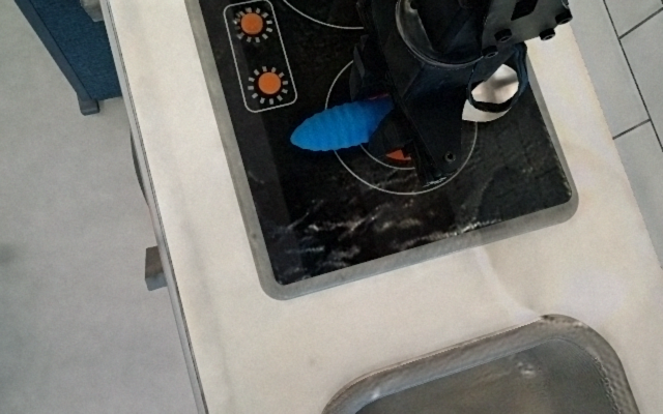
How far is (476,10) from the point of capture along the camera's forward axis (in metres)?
0.19

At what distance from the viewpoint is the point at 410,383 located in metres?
0.31

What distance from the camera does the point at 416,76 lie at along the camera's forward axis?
9.34 inches

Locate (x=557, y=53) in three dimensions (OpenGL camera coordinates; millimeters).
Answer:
(144, 98, -369)

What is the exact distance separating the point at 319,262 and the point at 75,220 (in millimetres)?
771

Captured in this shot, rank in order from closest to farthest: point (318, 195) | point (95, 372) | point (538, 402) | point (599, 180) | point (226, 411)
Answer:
point (226, 411)
point (318, 195)
point (599, 180)
point (538, 402)
point (95, 372)

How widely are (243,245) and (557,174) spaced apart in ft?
0.62

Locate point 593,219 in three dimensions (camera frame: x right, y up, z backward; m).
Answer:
(0.157, -0.008, -0.349)

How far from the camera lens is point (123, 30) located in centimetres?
33.2

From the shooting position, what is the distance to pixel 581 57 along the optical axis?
0.37 metres

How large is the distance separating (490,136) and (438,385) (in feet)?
0.55

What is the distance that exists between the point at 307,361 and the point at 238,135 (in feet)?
0.43

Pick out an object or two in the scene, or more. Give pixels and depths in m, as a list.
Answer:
- spoon (336,131): 0.312 m

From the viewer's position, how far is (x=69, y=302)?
3.078 ft

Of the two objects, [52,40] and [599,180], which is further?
[52,40]

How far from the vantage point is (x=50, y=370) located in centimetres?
91.4

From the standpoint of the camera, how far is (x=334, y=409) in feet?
0.99

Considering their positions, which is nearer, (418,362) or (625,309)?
(418,362)
